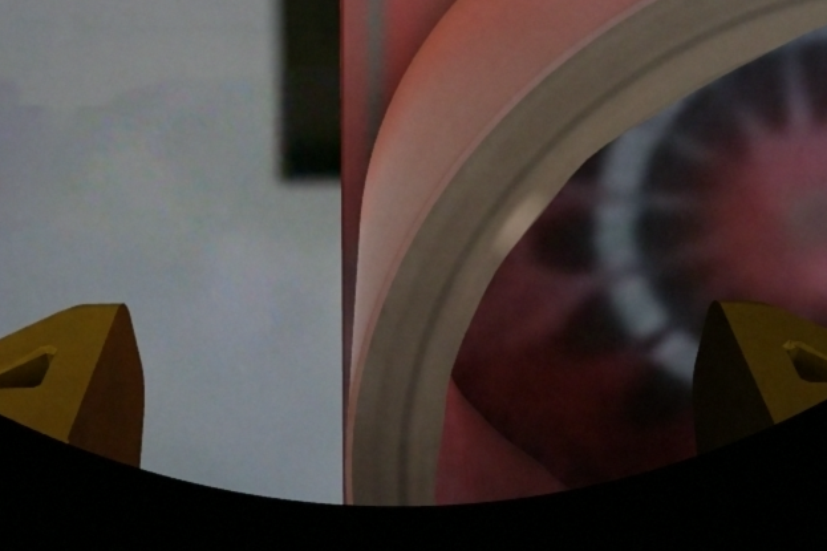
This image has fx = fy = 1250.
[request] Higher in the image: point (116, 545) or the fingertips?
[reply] the fingertips
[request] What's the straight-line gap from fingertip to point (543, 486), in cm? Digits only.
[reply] 4.8
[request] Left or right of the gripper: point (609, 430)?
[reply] right
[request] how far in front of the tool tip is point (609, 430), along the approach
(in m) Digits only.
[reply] 0.017
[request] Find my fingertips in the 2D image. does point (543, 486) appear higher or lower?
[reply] lower
